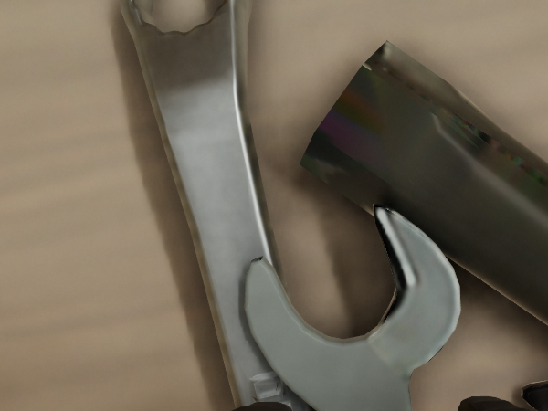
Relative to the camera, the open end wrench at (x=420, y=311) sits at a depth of 0.134 m.
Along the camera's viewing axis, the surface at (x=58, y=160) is 0.161 m out.
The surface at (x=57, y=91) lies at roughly 0.160 m from the camera.
